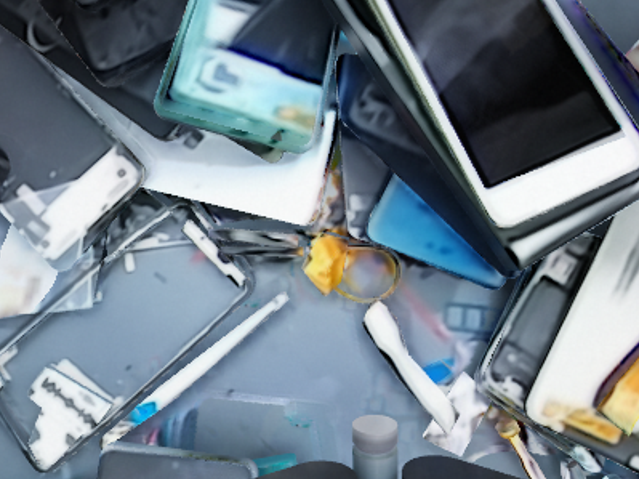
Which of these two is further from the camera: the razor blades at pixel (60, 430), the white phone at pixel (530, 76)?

the razor blades

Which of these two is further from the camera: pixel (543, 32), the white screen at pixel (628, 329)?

the white screen at pixel (628, 329)

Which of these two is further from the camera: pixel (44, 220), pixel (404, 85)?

pixel (44, 220)

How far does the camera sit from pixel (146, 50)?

225 millimeters

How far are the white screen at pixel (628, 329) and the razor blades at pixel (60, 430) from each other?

292 millimeters

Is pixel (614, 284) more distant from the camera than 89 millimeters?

yes

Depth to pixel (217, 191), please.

244 millimeters

